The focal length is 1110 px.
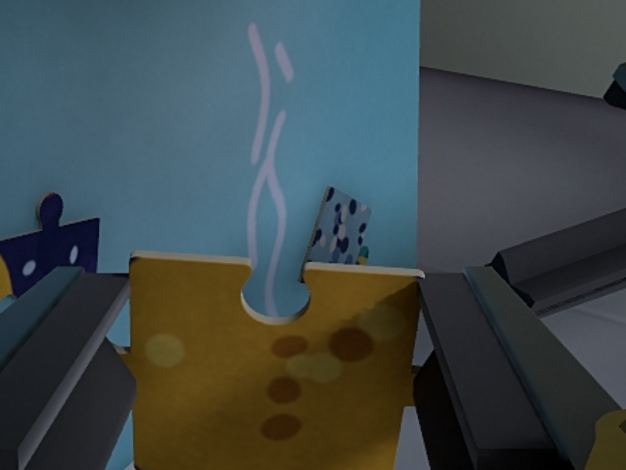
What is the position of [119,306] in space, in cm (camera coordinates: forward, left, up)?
(15.8, 2.8, -1.0)

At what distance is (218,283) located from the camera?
0.167 metres

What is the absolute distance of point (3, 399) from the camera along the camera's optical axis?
0.117m

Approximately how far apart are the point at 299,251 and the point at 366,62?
89 millimetres

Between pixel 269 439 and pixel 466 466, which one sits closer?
pixel 466 466

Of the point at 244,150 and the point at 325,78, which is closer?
the point at 244,150

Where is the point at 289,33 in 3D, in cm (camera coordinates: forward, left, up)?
(43.2, 0.9, 7.9)

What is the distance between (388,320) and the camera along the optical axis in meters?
0.170

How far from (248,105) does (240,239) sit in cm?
5.4

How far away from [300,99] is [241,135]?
0.138 feet

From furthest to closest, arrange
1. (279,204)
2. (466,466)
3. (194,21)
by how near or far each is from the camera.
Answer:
1. (279,204)
2. (194,21)
3. (466,466)

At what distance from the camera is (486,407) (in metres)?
0.115

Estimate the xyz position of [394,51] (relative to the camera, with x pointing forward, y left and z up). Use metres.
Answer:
(0.512, -0.038, 0.085)

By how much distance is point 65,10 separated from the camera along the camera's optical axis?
326 mm

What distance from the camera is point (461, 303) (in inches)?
6.01

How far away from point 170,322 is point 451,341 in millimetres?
52

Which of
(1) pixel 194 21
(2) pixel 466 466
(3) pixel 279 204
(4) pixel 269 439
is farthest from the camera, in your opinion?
(3) pixel 279 204

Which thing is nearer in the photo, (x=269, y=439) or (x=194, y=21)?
(x=269, y=439)

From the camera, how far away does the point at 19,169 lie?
0.325 metres

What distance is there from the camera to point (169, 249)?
397 millimetres

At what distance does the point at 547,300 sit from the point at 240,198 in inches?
5.48

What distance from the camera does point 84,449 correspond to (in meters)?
0.141

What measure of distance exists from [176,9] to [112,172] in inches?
2.32
